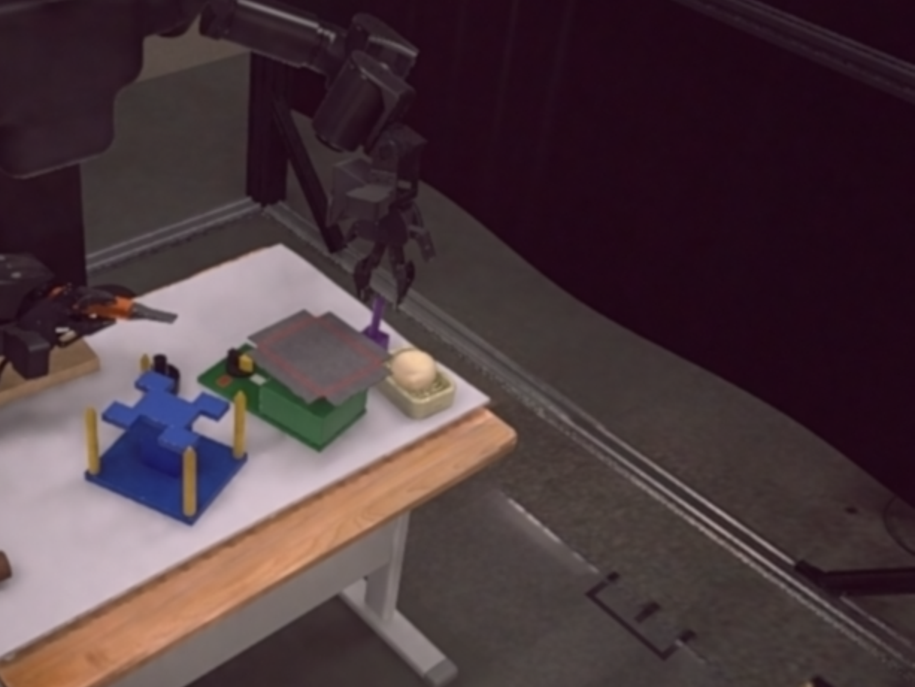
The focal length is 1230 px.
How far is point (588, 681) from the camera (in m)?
2.18
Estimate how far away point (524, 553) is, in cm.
241.0
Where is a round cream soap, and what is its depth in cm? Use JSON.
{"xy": [421, 365], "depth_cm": 179.8}
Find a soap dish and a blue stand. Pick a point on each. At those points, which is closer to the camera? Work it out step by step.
Soap dish: at (391, 392), depth ≈ 180.5 cm
Blue stand: at (151, 457), depth ≈ 163.9 cm
Depths: 163.9 < 180.5
Closer: blue stand
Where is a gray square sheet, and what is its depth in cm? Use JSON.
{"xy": [293, 353], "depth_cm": 170.8}
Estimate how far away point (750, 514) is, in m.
2.54
